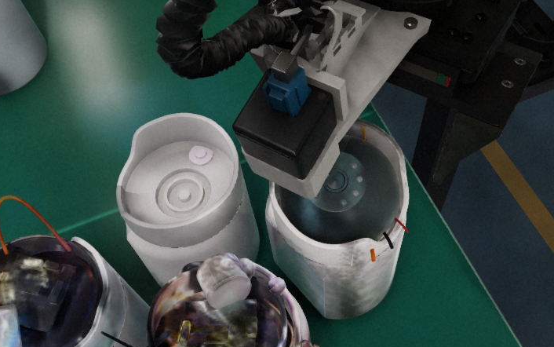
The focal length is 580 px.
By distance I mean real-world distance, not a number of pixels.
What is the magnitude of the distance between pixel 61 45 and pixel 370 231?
0.407 m

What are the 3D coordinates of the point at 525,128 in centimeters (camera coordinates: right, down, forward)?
(58.0, -10.5, 137.4)

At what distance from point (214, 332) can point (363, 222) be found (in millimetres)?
103

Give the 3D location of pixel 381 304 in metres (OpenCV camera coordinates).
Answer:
(0.077, 0.097, 0.430)

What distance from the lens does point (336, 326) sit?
1.392 feet

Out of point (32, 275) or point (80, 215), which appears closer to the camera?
point (32, 275)

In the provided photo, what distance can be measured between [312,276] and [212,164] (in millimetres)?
102

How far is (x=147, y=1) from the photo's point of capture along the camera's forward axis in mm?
612

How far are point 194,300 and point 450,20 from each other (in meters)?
0.197

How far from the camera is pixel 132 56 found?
1.884ft

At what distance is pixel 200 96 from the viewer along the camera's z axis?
1.778 feet

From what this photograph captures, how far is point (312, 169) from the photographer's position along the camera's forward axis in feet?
0.754

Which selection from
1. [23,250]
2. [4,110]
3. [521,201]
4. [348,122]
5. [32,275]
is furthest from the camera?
[521,201]

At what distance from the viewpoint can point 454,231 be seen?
125.8 centimetres

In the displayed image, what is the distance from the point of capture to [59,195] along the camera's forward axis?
0.499 m

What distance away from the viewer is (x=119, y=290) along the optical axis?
13.47 inches

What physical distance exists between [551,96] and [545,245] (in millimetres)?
394

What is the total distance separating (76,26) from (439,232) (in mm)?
415

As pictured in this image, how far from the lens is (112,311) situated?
326 millimetres

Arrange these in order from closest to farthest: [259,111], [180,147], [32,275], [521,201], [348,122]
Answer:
1. [259,111]
2. [348,122]
3. [32,275]
4. [180,147]
5. [521,201]

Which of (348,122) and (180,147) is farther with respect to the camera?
(180,147)

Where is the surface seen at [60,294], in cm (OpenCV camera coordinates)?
(-11.8, 6.6, 31.4)

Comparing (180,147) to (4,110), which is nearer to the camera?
(180,147)
